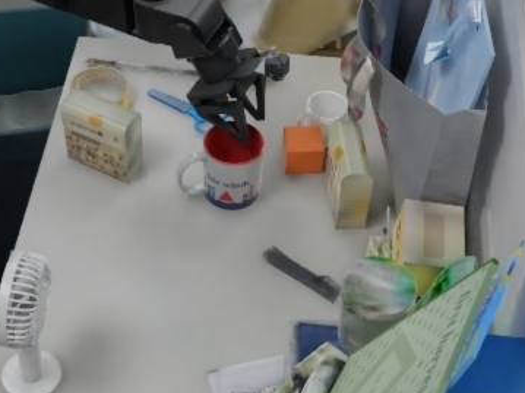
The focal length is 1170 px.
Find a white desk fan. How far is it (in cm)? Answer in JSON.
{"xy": [43, 376], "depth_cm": 141.8}
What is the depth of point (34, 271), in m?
1.322
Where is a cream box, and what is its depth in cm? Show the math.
Position in the image: (106, 139)
Opposite edges: (61, 119), (142, 152)
Size in the image = √((142 − 61)² + (152 − 119)²) = 87 px
Physical size ≈ 12.1 cm
Distance = focal length × physical size / size in the image = 1170 × 12.1 / 87 = 162.7 cm
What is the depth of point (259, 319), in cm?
149.7
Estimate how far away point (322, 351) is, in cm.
144.1
